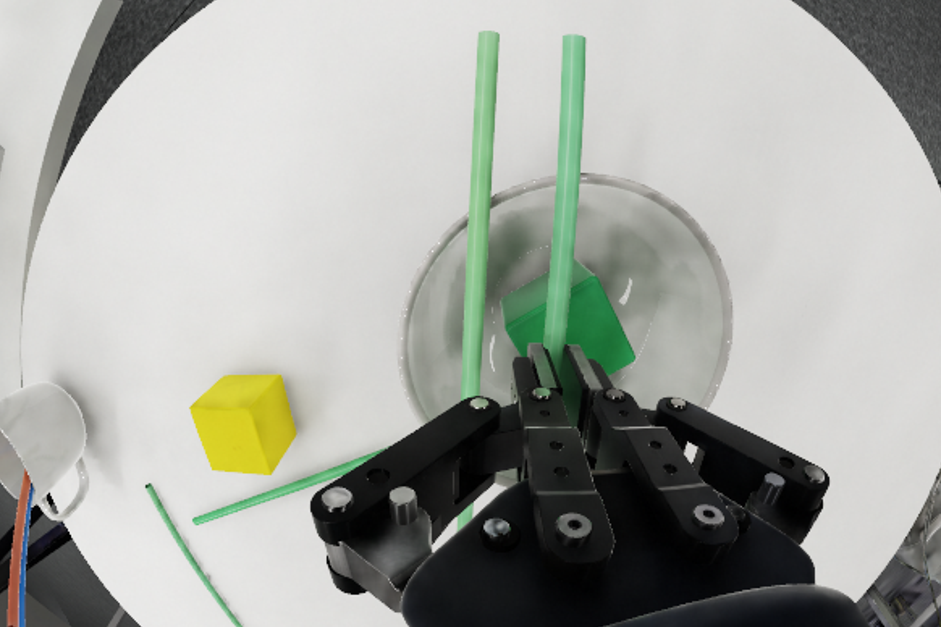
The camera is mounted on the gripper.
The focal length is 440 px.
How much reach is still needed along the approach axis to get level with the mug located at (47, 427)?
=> The forward distance from the fingertips along the gripper's axis to the mug located at (47, 427) is 1.4 inches.
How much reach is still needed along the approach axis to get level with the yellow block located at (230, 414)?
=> The forward distance from the fingertips along the gripper's axis to the yellow block located at (230, 414) is 1.7 inches.
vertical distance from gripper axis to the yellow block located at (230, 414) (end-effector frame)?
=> For the arm to point straight at the yellow block located at (230, 414), its up/down shift in the gripper's own frame is 2.1 inches down.
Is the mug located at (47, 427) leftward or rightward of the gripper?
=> For alignment with the mug located at (47, 427), the direction of travel is left.
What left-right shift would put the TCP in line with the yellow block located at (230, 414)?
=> With respect to the gripper tips, the lateral displacement of the yellow block located at (230, 414) is 6.9 inches to the left.
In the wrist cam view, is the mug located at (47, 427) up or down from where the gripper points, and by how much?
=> The gripper's vertical error to the mug located at (47, 427), expressed in its own frame, is 3.3 inches down.
